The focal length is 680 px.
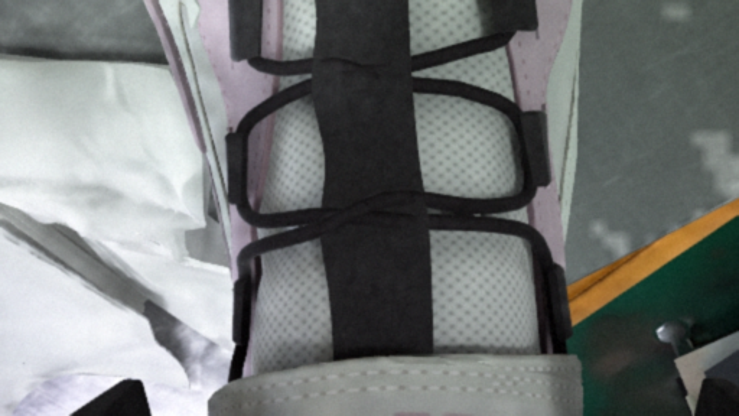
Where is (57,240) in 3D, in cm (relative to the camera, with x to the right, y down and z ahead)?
(-10.6, 1.1, 23.2)

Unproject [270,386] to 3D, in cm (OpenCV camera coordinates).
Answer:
(-1.4, 2.5, 9.4)

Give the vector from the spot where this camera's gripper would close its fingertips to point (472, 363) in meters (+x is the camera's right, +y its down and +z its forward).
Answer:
(0.006, -0.011, -0.018)

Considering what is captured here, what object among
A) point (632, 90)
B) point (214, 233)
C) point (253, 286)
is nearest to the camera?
point (253, 286)

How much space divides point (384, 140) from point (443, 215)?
15mm

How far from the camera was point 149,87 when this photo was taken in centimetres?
19.4

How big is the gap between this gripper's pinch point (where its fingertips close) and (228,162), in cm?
5.1

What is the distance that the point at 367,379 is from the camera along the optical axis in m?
0.09

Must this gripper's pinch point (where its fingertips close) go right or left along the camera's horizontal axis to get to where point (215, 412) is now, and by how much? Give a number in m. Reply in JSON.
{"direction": "left", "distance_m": 0.032}

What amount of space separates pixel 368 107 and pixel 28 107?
12.8 cm

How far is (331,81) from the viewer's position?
0.10m

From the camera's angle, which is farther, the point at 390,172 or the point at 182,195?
the point at 182,195

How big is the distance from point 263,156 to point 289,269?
0.072 feet

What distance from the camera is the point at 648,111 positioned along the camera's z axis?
0.684 feet

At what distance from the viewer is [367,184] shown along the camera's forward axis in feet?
0.33

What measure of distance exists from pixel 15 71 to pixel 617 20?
0.17 m

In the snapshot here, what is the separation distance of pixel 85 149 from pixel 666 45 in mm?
168

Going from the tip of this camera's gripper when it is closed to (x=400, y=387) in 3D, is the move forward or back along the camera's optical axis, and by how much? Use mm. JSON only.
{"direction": "back", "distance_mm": 21}

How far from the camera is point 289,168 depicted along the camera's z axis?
111 mm

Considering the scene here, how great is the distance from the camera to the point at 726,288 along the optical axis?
1.36 m

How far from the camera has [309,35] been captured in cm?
11.1

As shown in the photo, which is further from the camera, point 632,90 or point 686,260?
point 686,260

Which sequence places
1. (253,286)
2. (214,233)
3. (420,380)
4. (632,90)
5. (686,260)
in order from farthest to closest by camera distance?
(686,260) > (214,233) > (632,90) > (253,286) > (420,380)

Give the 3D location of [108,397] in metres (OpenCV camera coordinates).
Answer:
(-0.038, 0.028, 0.101)

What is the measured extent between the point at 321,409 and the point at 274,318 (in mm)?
21

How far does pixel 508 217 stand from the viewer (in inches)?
4.37
